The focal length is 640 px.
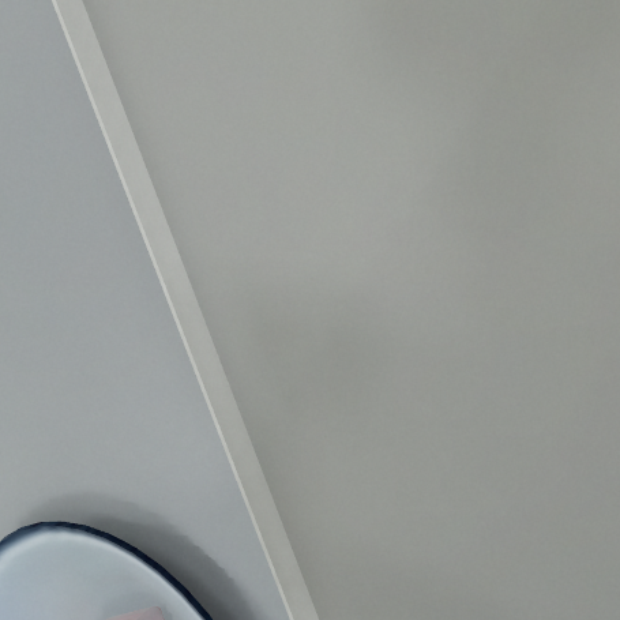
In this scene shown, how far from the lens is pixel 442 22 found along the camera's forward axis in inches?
4.42

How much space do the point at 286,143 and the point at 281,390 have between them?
0.05 metres

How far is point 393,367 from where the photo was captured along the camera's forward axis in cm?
12.8

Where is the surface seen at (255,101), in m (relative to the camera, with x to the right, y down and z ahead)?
(-0.011, -0.042, 0.131)

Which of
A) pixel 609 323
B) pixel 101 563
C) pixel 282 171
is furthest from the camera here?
pixel 101 563

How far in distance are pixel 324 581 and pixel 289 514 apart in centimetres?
1.7

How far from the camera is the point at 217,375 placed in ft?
0.48

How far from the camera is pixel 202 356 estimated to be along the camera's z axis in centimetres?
14.5

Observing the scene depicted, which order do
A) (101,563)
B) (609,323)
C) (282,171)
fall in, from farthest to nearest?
(101,563) → (282,171) → (609,323)

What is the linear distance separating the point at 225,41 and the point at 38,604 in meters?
0.27

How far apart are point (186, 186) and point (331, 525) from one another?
0.08m

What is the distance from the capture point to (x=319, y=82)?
12.4 cm

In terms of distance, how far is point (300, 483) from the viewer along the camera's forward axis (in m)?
0.14

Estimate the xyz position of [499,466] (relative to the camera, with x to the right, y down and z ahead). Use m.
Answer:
(0.037, 0.030, 0.121)

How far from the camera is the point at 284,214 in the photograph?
133mm

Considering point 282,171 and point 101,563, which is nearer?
point 282,171

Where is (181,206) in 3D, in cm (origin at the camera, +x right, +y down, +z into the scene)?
(-2.8, -2.3, 14.4)

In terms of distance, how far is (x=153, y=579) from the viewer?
0.25 m

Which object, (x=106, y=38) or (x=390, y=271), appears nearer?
(x=390, y=271)

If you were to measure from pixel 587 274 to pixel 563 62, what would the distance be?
0.116ft

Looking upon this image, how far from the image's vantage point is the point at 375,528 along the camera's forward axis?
0.446 ft
